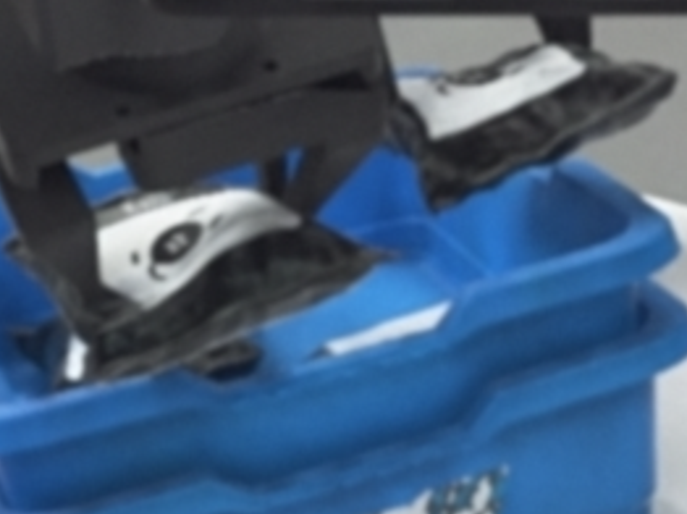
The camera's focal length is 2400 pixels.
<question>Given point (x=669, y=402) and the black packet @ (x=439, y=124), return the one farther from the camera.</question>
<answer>point (x=669, y=402)</answer>
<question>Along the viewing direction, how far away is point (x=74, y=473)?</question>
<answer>around 71.5 cm</answer>
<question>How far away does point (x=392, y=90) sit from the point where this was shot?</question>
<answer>around 77.6 cm</answer>
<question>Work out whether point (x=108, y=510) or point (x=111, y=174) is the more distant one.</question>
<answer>point (x=111, y=174)</answer>
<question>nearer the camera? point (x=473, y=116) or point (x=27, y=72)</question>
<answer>point (x=27, y=72)</answer>
